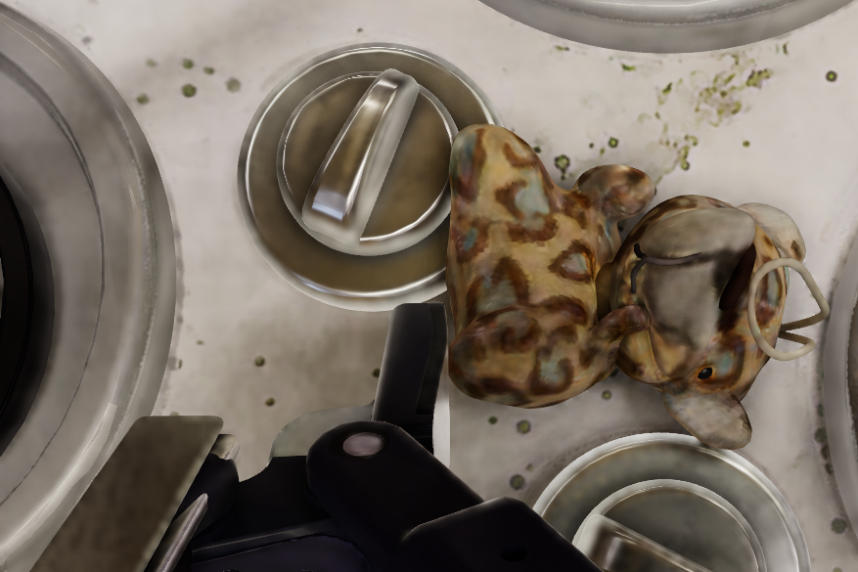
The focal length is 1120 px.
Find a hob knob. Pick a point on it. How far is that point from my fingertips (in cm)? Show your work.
Where the fingertips would meet: at (681, 328), depth ~ 17.0 cm
Hob knob: at (389, 193), depth ~ 20.8 cm
Ahead = object depth - fingertip depth = 20.8 - 17.0 = 3.8 cm
Right of the fingertips ~ -4.8 cm
Down from the fingertips ~ -2.7 cm
Distance = sqrt(ahead**2 + right**2 + down**2) = sqrt(3.8**2 + (-4.8)**2 + (-2.7)**2) = 6.7 cm
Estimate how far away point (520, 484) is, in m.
0.21
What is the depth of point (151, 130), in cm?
22.4
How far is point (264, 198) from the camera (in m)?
0.21
